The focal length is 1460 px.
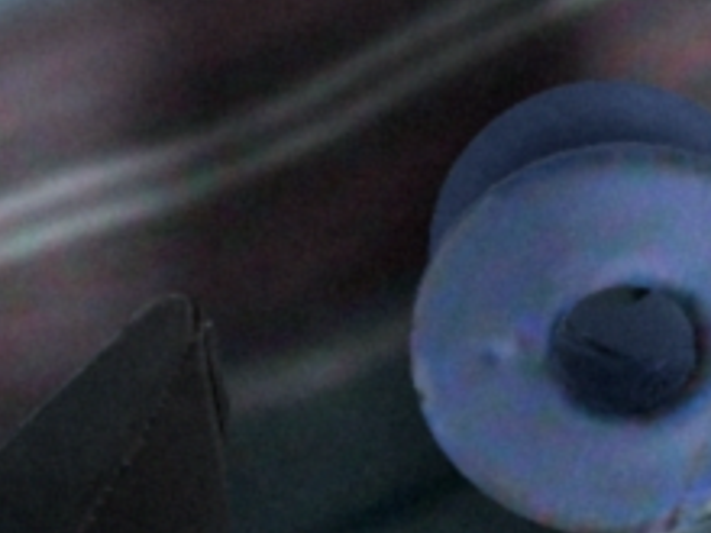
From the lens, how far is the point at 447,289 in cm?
10.3

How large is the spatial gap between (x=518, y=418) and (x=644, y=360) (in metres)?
0.013

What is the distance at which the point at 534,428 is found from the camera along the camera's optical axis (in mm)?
106

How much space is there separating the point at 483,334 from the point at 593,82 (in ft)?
0.083

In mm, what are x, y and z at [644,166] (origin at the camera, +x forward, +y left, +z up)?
(98, -20, 7)

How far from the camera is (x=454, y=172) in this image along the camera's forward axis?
119 mm

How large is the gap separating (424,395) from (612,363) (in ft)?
0.055

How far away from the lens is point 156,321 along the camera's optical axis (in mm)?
93

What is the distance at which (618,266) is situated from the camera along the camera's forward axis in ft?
0.331

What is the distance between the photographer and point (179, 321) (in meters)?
0.092

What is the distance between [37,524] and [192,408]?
19 mm

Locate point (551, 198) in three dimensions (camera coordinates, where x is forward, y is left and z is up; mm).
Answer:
(100, -13, 5)

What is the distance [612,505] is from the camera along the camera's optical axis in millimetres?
107

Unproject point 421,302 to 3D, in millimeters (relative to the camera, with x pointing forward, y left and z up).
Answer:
(103, -5, -2)

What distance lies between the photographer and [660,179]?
0.098m

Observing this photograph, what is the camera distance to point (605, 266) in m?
0.101
